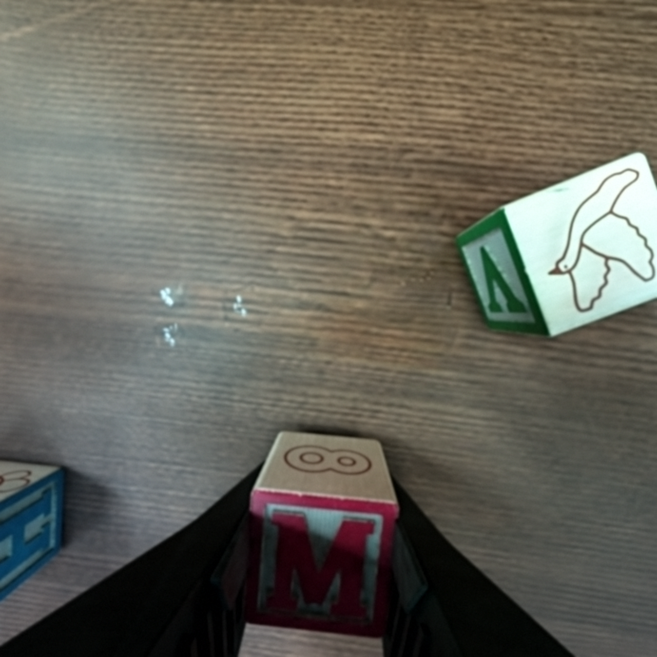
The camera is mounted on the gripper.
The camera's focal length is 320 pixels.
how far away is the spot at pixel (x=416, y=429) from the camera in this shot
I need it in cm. Looks like 10.0 cm.
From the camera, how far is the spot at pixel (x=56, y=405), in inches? Close to 4.1 in.
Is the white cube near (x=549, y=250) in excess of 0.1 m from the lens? No
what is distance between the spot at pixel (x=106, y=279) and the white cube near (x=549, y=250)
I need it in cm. Approximately 12.2 cm.
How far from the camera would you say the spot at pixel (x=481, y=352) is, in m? The depth is 0.098 m.
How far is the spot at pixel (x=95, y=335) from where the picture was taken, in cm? Depth: 10.3 cm.
